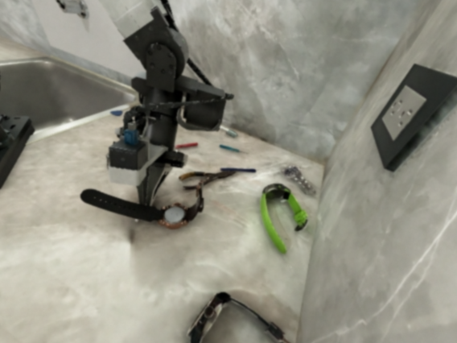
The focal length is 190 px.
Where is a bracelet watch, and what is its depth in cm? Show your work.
Location: (291, 171)
Opposite edges: (287, 167), (316, 191)
Size in the image = sqrt((316 - 287)**2 + (191 - 167)**2) = 38 px
True size ~ 8.7 cm
Depth = focal length * true size / size in the image = 190 * 8.7 / 38 = 43.5 cm
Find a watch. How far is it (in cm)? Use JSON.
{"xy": [276, 192], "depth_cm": 36.7}
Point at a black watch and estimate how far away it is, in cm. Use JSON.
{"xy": [268, 328], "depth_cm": 21.1}
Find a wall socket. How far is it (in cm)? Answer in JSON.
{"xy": [408, 126], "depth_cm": 17.0}
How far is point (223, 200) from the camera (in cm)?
36.7
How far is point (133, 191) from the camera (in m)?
0.34
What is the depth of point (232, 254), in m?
0.29
